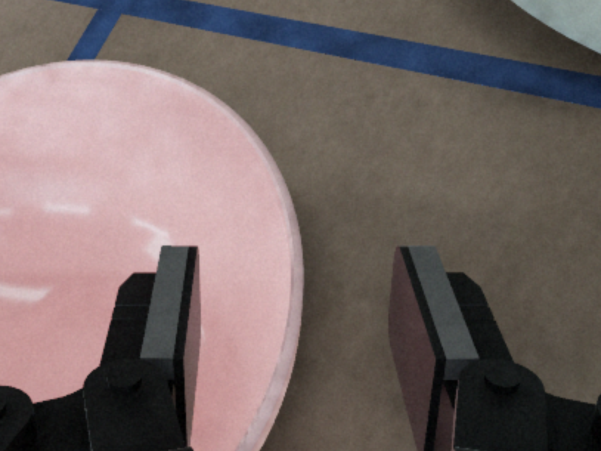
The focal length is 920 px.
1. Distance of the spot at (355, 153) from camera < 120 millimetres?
No
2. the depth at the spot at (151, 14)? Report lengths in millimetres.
314 millimetres
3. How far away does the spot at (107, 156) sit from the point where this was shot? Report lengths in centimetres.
24.7 centimetres
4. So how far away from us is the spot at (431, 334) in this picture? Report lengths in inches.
5.7 inches
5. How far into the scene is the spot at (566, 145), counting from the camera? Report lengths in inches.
10.0 inches
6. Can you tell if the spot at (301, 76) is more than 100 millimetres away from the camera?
Yes
